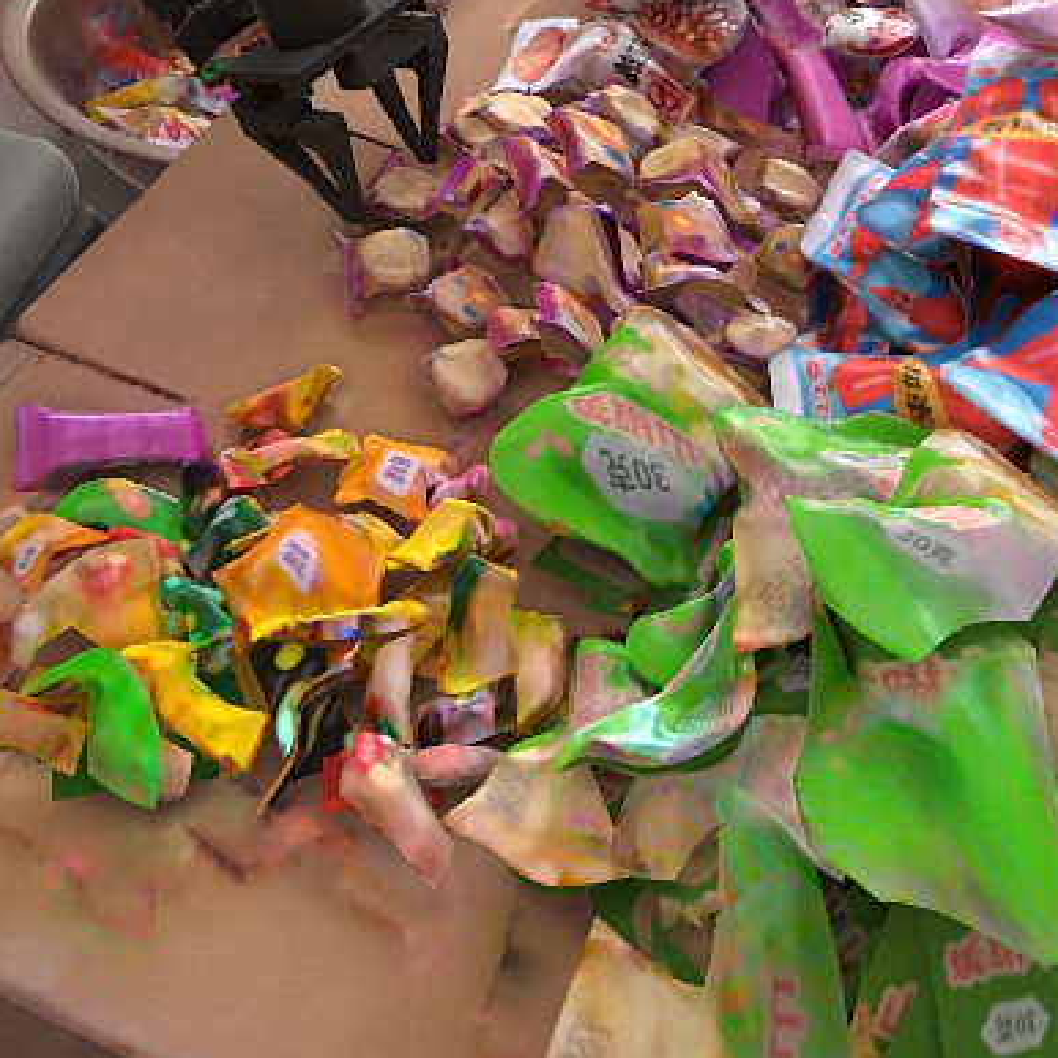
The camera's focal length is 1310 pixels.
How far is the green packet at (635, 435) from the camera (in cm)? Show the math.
Real size ≈ 10.1 cm
Edge pixels: (552, 393), (729, 484)
Apparent size = √((729 − 552)² + (484 − 393)²) = 199 px
Distance from the camera = focal length × real size / apparent size = 1310 × 10.1 / 199 = 66.5 cm
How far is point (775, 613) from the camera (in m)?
0.553
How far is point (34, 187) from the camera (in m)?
1.182
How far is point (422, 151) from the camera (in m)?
0.783
